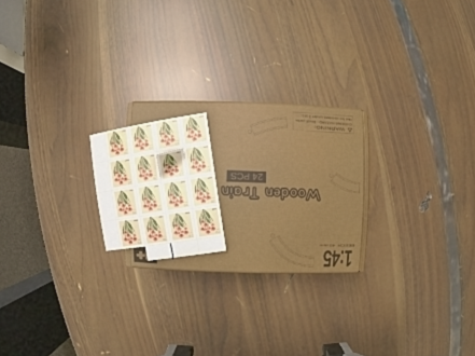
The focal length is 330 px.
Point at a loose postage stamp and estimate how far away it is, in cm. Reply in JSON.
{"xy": [169, 163], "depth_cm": 25.8}
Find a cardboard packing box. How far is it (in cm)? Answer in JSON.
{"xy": [289, 223], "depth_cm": 26.9}
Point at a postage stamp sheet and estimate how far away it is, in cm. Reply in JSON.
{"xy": [192, 214], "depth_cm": 26.5}
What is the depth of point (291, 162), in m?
0.27
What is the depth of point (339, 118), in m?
0.27
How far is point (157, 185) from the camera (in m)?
0.26
